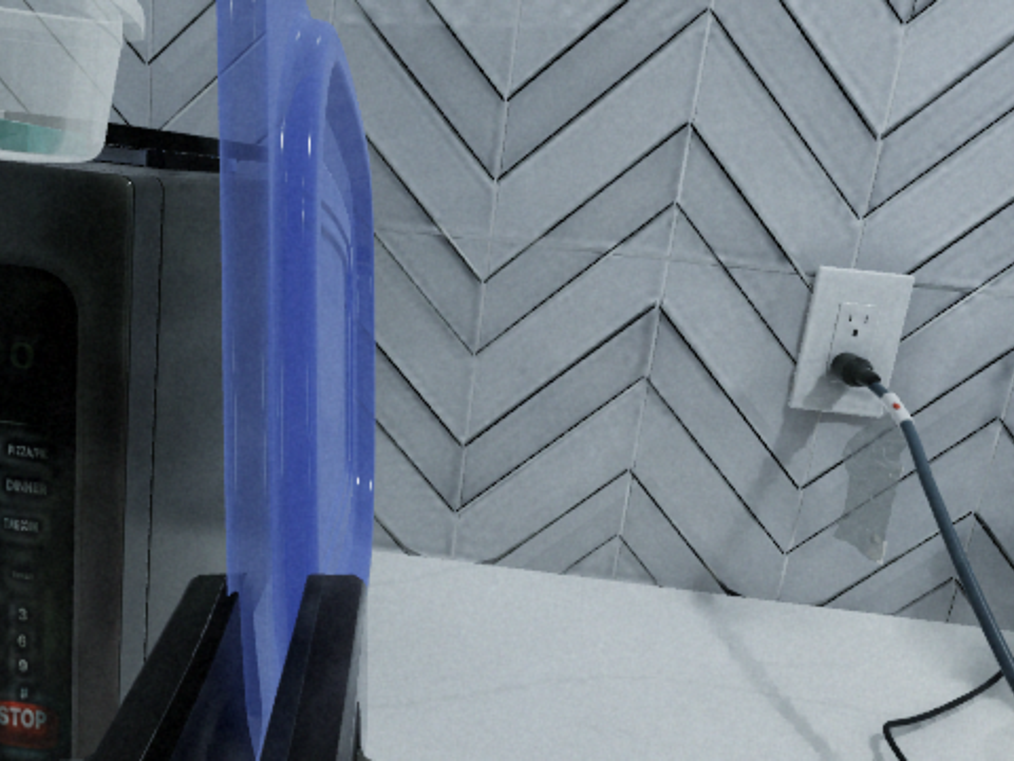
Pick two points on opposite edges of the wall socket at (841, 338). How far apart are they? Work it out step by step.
Actual size ≈ 7.8 cm
Opposite edges: (805, 331), (897, 351)
Apparent size = √((897 - 805)² + (351 - 331)²) = 94 px
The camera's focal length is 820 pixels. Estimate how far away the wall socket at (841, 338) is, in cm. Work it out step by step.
Distance from the camera = focal length × actual size / apparent size = 820 × 7.8 / 94 = 68.0 cm
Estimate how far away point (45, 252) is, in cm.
28.4
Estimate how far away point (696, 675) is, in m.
0.613
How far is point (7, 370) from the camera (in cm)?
29.8
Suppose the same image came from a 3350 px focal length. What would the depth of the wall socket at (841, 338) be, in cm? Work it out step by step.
Distance from the camera = focal length × actual size / apparent size = 3350 × 7.8 / 94 = 278.0 cm
